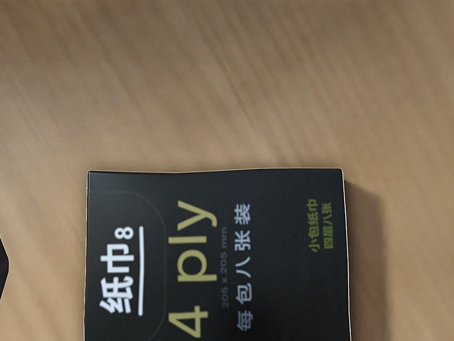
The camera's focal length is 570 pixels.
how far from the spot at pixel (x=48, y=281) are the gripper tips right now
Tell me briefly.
9.7 cm from the fingertips.
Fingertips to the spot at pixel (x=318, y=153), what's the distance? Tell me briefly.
Estimated at 7.3 cm.
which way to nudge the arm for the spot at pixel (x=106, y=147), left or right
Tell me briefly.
Left, that's it.
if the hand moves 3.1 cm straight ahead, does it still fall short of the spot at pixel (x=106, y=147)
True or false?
true
